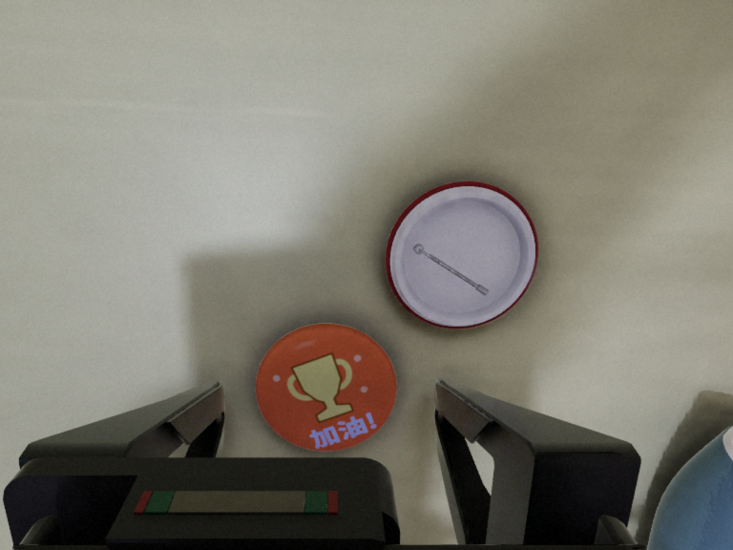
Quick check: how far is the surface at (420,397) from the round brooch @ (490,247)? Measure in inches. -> 2.4 inches
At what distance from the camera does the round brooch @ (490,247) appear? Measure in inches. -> 7.1 inches
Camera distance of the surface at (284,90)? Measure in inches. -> 6.5 inches
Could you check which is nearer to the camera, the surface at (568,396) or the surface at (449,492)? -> The surface at (449,492)
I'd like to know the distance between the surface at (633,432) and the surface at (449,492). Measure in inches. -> 3.6 inches
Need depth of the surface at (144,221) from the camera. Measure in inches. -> 6.8 inches
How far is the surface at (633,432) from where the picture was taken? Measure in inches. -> 8.3 inches
